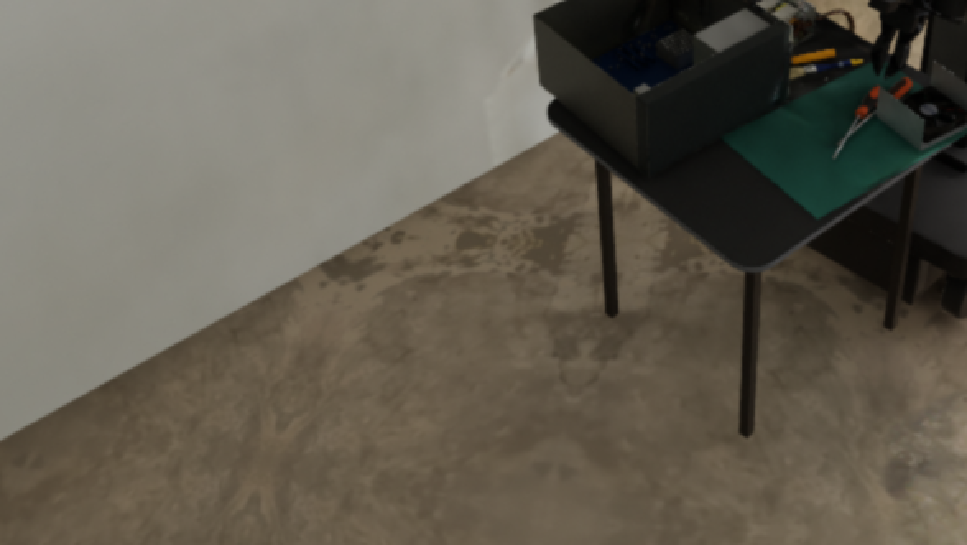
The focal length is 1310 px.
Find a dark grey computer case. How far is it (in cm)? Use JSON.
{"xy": [683, 61], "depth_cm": 304.7}
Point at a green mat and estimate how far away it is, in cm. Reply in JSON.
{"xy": [803, 149], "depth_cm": 282.0}
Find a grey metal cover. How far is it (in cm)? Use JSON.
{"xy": [905, 122], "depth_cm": 278.3}
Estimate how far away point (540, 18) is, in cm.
296.4
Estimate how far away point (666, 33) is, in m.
3.160
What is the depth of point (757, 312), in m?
2.849
